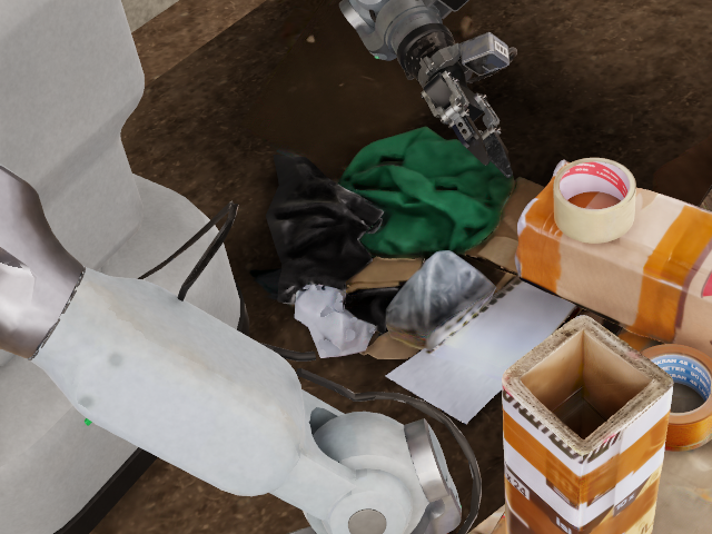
**Which one is less deep in the scene, the black plastic bag at (x=333, y=250) or the wide tape roll at (x=601, y=231)?
(1) the wide tape roll
(2) the black plastic bag**
(1) the wide tape roll

**Out of the tall cardboard box at (x=582, y=433) and the white paper at (x=340, y=337), which one is the farther away?
(1) the tall cardboard box
(2) the white paper**
(2) the white paper

**depth from camera for pixel (x=217, y=414)
(1) 0.47 m
(2) 0.73 m
(3) 0.30 m
(4) 1.14 m**
(2) 0.73 m

**Let me know the depth of the grey plastic bag at (x=453, y=296).
(1) 1.64 m
(2) 2.94 m**
(1) 1.64 m

**Quick one: depth of pixel (x=504, y=264)?
(1) 3.68 m
(2) 1.75 m**
(2) 1.75 m

